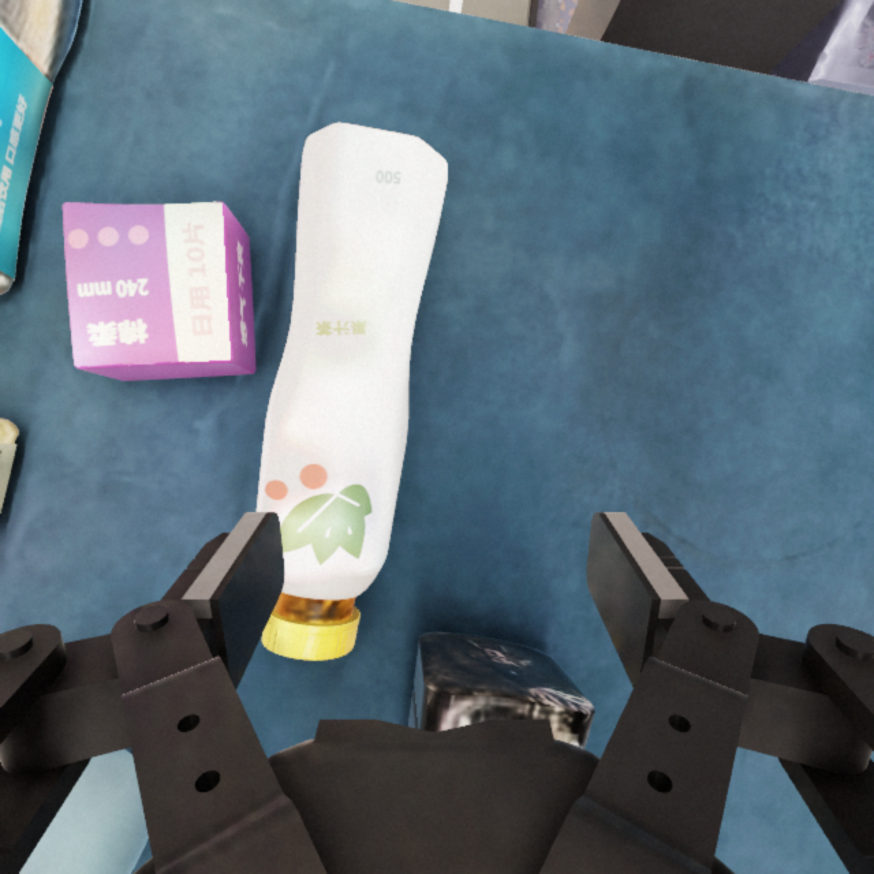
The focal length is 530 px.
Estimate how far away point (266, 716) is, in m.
0.260
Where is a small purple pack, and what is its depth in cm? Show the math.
Location: (133, 284)
Opposite edges: (155, 204), (164, 379)
Size in the image = sqrt((164 - 155)^2 + (379 - 204)^2) = 175 px
Physical size ≈ 7.5 cm
Distance from the camera = focal length * physical size / size in the image = 530 * 7.5 / 175 = 22.7 cm
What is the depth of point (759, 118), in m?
0.290
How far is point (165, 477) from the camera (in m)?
0.259
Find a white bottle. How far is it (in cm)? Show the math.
Location: (355, 172)
Opposite edges: (303, 621), (380, 130)
Size in the image = sqrt((380 - 303)^2 + (621 - 130)^2) = 497 px
Physical size ≈ 19.9 cm
Distance from the camera = focal length * physical size / size in the image = 530 * 19.9 / 497 = 21.2 cm
